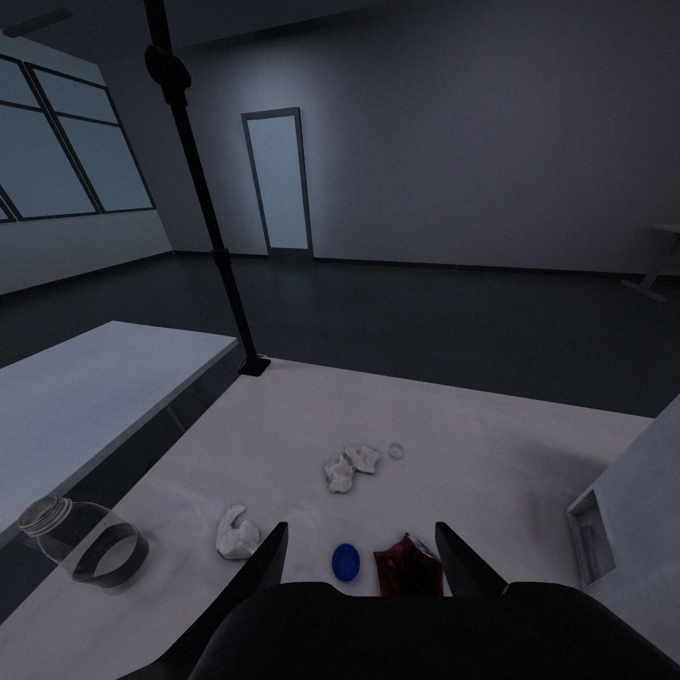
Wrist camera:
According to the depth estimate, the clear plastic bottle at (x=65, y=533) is 25.5 centimetres from the camera.
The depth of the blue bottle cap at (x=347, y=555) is 34.2 centimetres.
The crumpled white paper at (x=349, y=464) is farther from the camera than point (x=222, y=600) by 36.7 centimetres.
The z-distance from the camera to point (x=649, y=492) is 23.9 centimetres.
